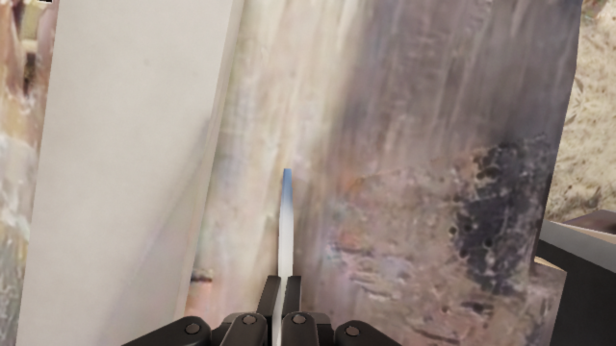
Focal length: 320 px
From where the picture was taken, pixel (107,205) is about 5.4 inches away.
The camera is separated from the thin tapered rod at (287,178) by 5.8 inches.
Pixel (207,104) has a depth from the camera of 5.2 inches.
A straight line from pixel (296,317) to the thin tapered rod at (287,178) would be 2.4 inches long.
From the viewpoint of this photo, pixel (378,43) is 5.6 inches away.
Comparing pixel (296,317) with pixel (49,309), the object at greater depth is pixel (49,309).
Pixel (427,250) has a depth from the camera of 6.0 inches.
